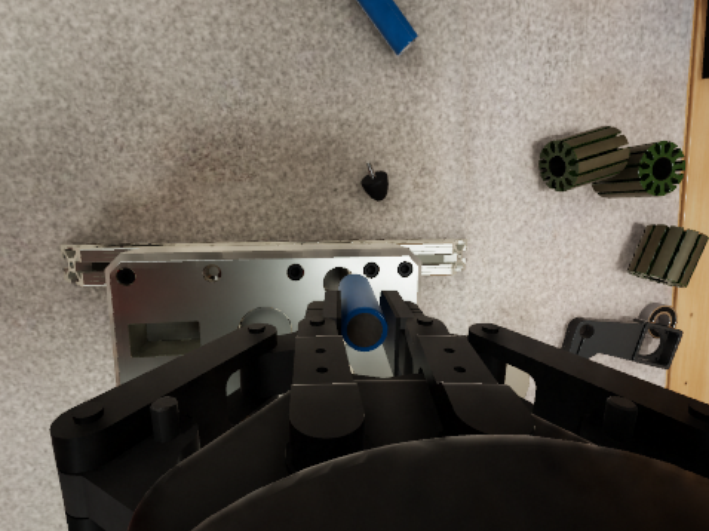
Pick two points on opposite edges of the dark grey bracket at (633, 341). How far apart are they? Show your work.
Physical span ≈ 9.4 cm
Edge pixels: (566, 332), (677, 347)
Apparent span = √((677 − 566)² + (347 − 332)²) = 112 px
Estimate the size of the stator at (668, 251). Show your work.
Physical span ≈ 5.0 cm
Edge pixels: (655, 282), (679, 227)
Apparent span = √((679 − 655)² + (282 − 227)²) = 60 px
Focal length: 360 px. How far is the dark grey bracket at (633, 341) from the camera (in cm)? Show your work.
Depth = focal length × physical span / apparent span = 360 × 9.4 / 112 = 30.2 cm
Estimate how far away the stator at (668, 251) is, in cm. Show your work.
Depth = focal length × physical span / apparent span = 360 × 5.0 / 60 = 30.0 cm
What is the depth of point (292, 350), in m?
0.108
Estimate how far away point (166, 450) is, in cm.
7.0
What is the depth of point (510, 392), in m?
0.063
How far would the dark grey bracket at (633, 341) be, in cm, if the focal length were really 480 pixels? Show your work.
Depth = focal length × physical span / apparent span = 480 × 9.4 / 112 = 40.3 cm
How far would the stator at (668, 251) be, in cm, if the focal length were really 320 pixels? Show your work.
Depth = focal length × physical span / apparent span = 320 × 5.0 / 60 = 26.7 cm
